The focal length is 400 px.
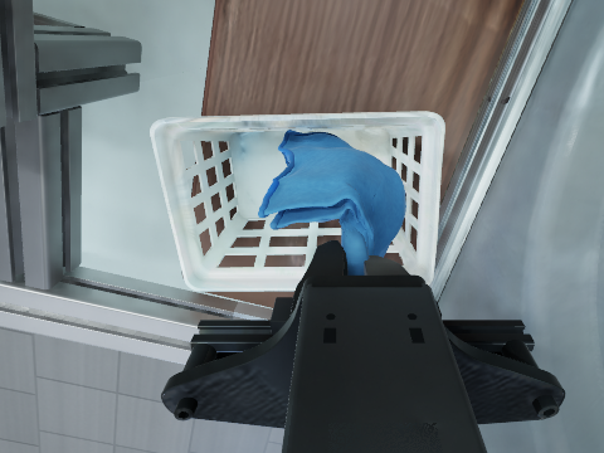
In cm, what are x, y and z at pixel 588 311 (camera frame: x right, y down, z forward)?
(12.0, 3.6, 15.8)

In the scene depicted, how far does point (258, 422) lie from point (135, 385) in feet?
5.63

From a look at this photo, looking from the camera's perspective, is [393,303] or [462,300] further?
[462,300]

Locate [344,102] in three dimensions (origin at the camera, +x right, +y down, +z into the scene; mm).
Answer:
(27, -79, 255)

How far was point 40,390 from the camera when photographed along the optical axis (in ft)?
5.46

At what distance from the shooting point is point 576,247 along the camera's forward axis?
0.542 feet

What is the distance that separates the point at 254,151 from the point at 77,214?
0.453ft

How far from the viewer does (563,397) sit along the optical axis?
9.5 cm

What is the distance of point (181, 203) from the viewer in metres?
0.23

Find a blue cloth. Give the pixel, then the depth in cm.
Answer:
[368,203], 16.9 cm

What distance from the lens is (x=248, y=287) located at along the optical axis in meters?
0.24

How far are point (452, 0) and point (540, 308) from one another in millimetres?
177

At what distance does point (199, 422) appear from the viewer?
1663mm

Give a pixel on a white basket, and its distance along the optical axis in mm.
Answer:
(378,130), 257 mm

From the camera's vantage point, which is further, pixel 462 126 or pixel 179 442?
pixel 179 442

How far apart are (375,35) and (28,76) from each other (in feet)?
0.62

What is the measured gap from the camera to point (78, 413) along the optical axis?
1.70 m

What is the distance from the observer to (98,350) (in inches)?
61.00

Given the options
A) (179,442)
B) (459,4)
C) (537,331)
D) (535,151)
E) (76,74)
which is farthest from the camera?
(179,442)
